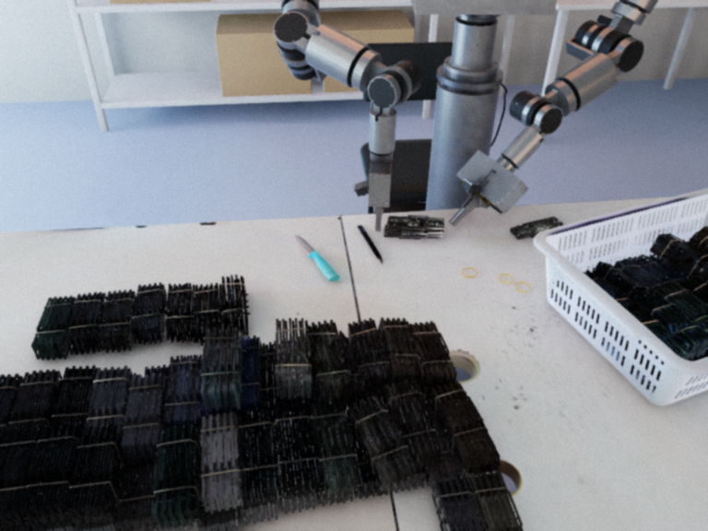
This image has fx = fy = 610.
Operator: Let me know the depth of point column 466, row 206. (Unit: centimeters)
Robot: ~133.4cm.
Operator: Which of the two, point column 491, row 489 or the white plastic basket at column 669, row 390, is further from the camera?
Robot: The white plastic basket at column 669, row 390.
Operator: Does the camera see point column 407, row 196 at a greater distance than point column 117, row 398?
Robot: Yes.
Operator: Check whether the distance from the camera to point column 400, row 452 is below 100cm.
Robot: Yes.
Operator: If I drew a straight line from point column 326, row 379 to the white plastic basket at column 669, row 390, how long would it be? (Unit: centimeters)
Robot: ~52.9cm.
